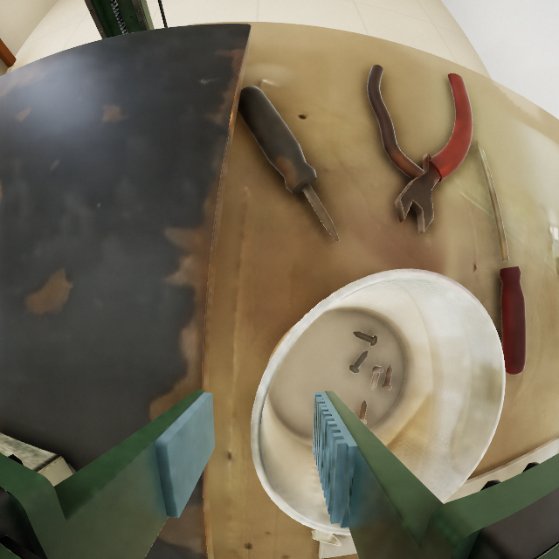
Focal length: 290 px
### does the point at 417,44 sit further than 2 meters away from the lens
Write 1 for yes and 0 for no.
0

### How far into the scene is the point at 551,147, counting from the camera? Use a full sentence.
Looking through the camera, the point at 551,147 is about 0.223 meters away.

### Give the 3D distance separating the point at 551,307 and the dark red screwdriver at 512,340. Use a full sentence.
The actual distance between the point at 551,307 and the dark red screwdriver at 512,340 is close to 0.100 meters.

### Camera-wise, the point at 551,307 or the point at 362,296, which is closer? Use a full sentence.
Of the two, the point at 551,307 and the point at 362,296, the one nearest the camera is the point at 362,296.

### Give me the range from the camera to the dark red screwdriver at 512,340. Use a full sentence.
Seen from the camera, the dark red screwdriver at 512,340 lies at a depth of 0.161 meters.

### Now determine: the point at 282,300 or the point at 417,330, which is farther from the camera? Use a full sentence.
For the point at 282,300 versus the point at 417,330, the deeper object is the point at 282,300.

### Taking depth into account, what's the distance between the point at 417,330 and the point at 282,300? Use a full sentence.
From the point at 417,330 to the point at 282,300 it is 0.082 meters.

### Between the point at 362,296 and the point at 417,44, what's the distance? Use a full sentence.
The 3D distance between the point at 362,296 and the point at 417,44 comes to 1.871 meters.

